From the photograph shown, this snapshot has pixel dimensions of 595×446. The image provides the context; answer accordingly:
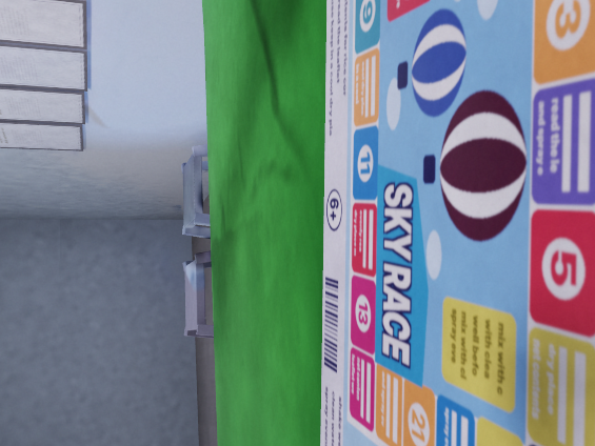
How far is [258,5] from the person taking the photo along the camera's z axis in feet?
1.596

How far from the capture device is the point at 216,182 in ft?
2.134

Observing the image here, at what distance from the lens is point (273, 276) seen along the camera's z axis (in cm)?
44.3

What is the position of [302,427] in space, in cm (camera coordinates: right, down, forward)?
(0.3, 11.1, 37.9)

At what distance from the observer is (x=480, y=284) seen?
0.122 metres

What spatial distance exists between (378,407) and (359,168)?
59 millimetres

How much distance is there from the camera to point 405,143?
150 millimetres

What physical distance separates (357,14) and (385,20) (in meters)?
0.018

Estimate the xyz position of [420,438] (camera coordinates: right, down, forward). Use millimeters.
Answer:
(26, 45, 144)

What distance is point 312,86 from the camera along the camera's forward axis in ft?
1.193

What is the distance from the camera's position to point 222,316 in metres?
0.614

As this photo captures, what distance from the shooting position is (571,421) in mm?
100

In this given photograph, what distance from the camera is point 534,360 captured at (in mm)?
108

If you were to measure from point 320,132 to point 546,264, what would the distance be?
9.91 inches

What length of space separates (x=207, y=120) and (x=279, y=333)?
33.3 cm

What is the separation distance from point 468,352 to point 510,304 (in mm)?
17

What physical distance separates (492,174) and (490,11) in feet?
0.095

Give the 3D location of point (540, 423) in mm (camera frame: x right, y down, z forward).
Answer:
(38, 31, 106)
